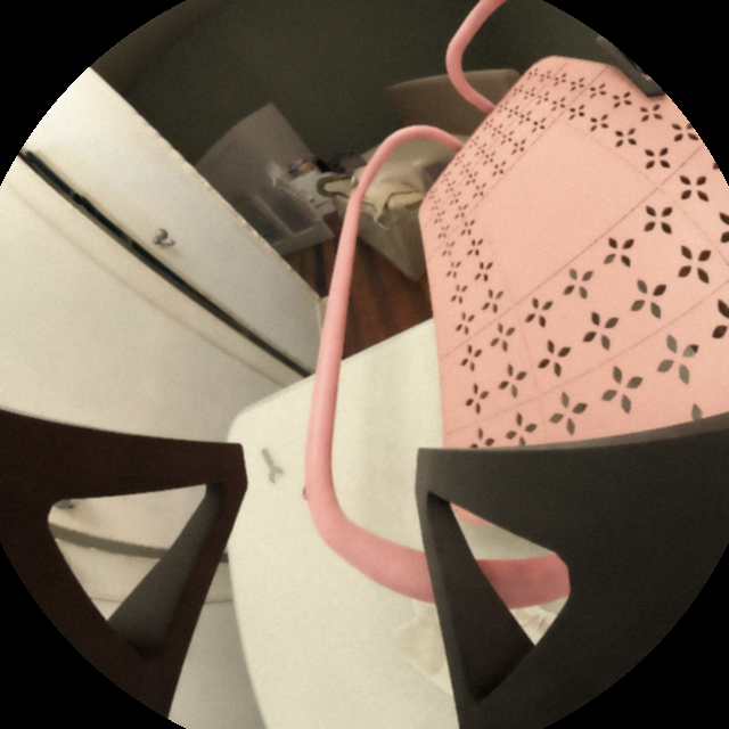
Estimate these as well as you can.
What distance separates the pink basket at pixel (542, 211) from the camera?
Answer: The pink basket at pixel (542, 211) sits about 142 mm away.
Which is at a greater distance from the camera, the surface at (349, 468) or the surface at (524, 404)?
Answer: Looks like the surface at (349, 468).
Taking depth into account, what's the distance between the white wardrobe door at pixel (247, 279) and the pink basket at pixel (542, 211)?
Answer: Somewhere around 840 mm.
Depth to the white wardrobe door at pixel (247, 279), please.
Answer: Roughly 805 mm from the viewpoint.
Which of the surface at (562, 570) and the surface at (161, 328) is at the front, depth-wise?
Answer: The surface at (562, 570) sits closer.
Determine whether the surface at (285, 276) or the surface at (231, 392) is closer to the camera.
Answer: That would be the surface at (231, 392).
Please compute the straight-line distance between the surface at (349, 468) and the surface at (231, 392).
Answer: They're about 429 mm apart.
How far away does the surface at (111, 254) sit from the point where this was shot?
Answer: Estimated at 375 mm.
